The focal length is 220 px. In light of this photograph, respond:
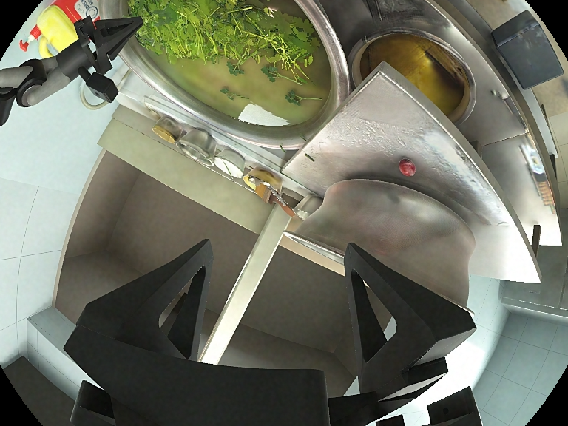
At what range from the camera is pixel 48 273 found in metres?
0.678

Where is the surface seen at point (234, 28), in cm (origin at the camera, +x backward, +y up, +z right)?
(-30.0, 33.7, -9.0)

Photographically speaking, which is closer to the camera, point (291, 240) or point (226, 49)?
point (226, 49)

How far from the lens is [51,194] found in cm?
59.8

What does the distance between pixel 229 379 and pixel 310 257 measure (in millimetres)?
966

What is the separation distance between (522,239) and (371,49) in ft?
1.680

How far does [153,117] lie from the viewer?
81.1cm

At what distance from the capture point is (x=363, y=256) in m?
0.096

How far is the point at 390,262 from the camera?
306 millimetres

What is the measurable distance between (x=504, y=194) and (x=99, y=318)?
498 millimetres

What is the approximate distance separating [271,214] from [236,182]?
0.209 meters

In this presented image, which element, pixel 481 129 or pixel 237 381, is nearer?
pixel 237 381

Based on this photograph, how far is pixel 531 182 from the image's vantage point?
32.7cm

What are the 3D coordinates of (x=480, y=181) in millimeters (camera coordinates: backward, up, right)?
(-254, 50, 314)

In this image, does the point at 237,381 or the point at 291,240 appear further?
the point at 291,240

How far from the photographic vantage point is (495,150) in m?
0.357

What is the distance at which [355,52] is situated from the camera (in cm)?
29.7
